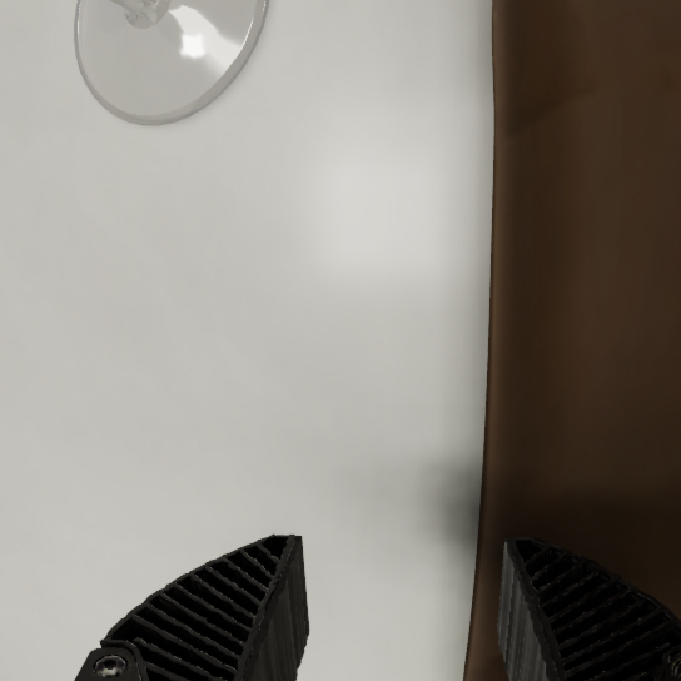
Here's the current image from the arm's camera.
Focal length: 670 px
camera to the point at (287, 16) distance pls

16.4cm.

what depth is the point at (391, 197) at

16.4cm.

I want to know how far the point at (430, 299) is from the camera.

16.6cm.

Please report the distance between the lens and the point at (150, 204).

19.2cm.

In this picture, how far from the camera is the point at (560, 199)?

13.5cm.

